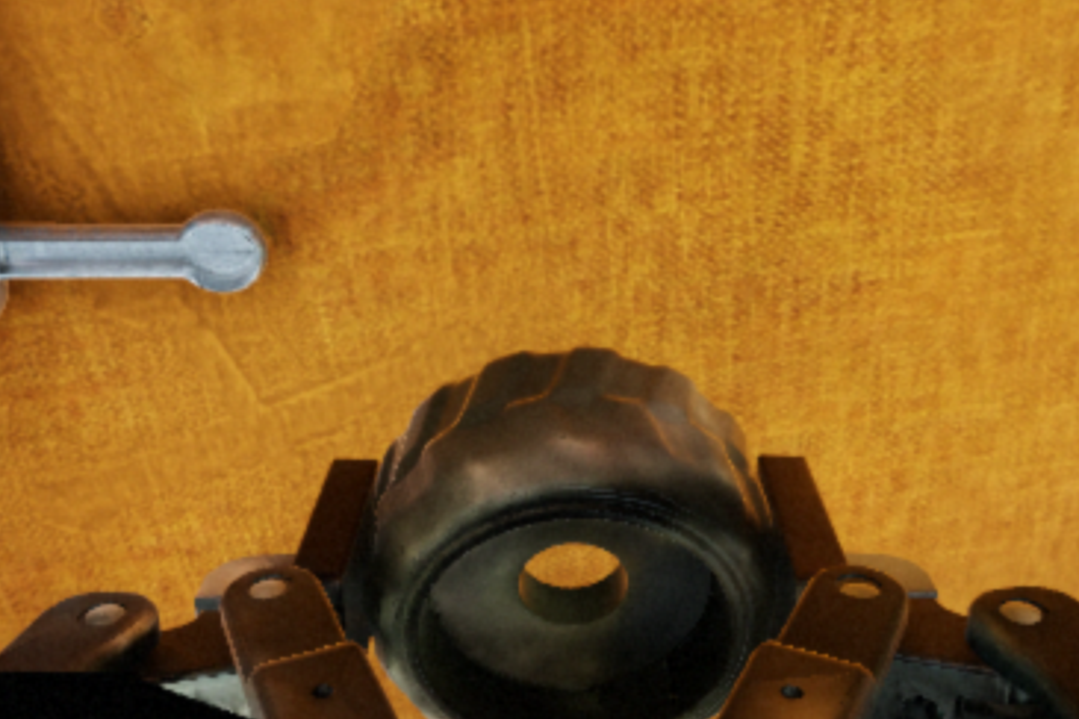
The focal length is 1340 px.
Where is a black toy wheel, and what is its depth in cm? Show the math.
Location: (458, 658)
Edges: (369, 539), (775, 539)
Span in pixels = 775 - 369 = 406 px
Actual span ≈ 5.4 cm
Depth = focal length * actual span / span in pixels = 1340 * 5.4 / 406 = 17.8 cm
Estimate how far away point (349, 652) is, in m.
0.140
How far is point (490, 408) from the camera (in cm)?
18.1
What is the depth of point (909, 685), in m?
0.157
